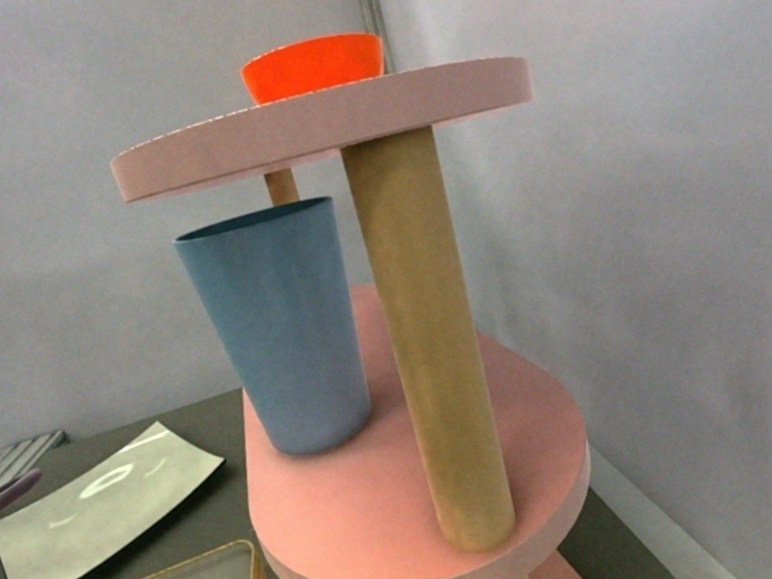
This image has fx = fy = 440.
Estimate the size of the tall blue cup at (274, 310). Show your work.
True span ≈ 14.7 cm
Endpoints: (250, 212), (310, 453)
Span in pixels = √((310 - 250)² + (453 - 212)²) = 248 px
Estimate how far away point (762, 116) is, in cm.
21.2
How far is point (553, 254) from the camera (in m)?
0.43
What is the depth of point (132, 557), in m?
0.46
